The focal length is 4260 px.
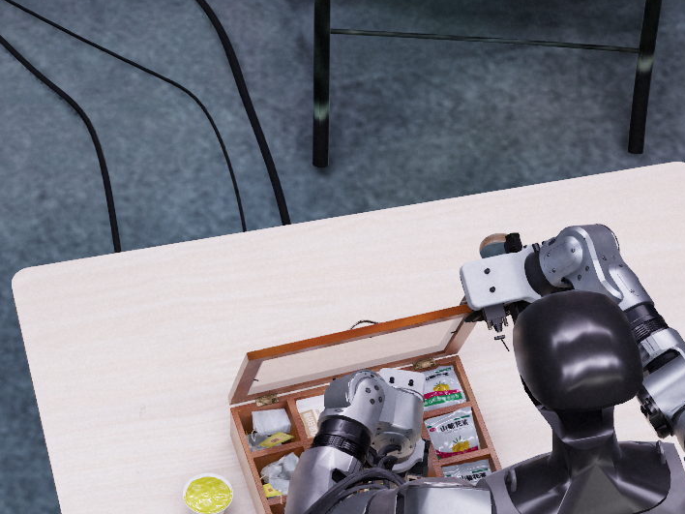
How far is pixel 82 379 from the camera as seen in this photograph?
4.67 m

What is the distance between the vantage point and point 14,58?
5.75 metres

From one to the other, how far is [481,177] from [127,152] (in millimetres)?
471

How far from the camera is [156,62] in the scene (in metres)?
5.75

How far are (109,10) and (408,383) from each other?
1507 mm

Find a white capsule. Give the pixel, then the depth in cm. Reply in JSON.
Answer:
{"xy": [216, 498], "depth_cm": 454.2}

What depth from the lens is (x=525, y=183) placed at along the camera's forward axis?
5.64 metres

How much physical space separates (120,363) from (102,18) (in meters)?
1.19

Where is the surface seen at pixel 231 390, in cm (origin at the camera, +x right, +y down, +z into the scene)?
(-11.9, 14.3, 455.7)

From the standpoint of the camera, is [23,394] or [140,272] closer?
[140,272]

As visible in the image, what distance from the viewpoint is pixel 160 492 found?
4.59 metres

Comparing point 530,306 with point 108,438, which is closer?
point 530,306

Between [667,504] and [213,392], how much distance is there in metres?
0.79

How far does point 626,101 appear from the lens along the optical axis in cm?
573.3

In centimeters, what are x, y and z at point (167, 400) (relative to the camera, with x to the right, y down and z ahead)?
(-19.1, 15.7, 466.0)

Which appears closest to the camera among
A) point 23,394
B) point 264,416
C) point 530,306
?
point 530,306

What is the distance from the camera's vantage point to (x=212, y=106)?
5.71 metres

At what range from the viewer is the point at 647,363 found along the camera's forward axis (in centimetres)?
427.0
